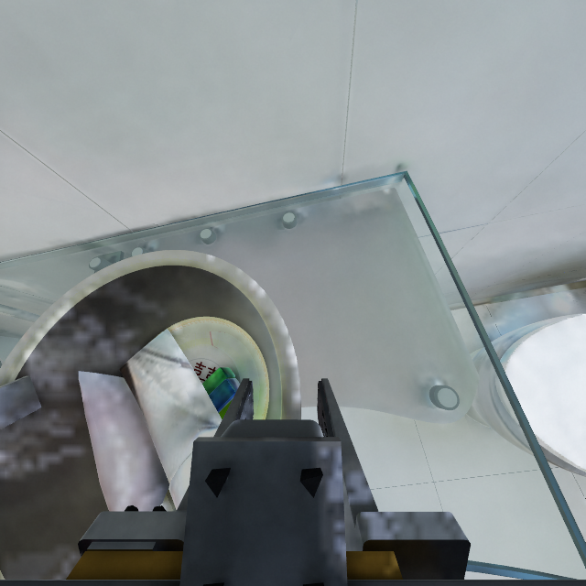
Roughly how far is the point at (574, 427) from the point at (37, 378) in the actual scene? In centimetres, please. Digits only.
84.2
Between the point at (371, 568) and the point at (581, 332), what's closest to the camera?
point at (371, 568)
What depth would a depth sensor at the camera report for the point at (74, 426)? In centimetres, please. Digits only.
18.6
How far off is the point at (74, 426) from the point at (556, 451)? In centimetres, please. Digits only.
77.8
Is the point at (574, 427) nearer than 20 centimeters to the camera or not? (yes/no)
No
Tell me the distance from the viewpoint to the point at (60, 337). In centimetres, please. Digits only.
18.2
